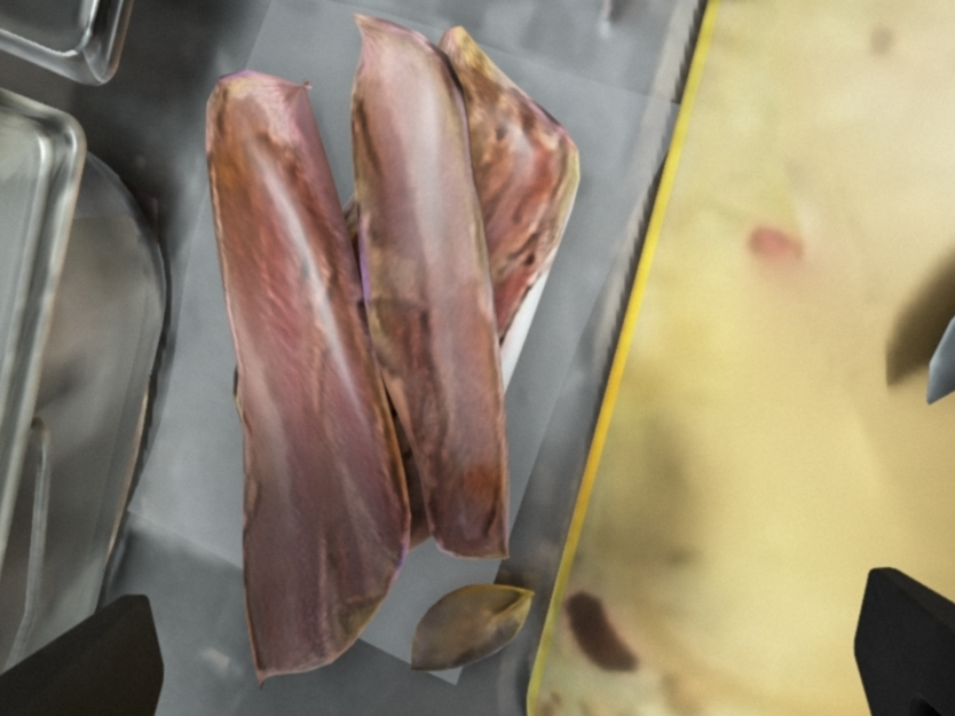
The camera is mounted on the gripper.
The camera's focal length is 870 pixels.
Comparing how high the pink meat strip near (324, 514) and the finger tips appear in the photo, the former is higher.
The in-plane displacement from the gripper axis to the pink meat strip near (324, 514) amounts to 5.1 cm to the left and 7.5 cm down.
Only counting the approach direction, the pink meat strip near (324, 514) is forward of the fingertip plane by 11.5 cm.
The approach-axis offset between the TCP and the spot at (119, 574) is 17.0 cm.
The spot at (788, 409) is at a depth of 23.4 cm.
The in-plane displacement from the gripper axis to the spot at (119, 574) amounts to 14.3 cm to the left and 14.4 cm down.
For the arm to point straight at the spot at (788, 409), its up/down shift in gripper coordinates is 4.1 cm down.
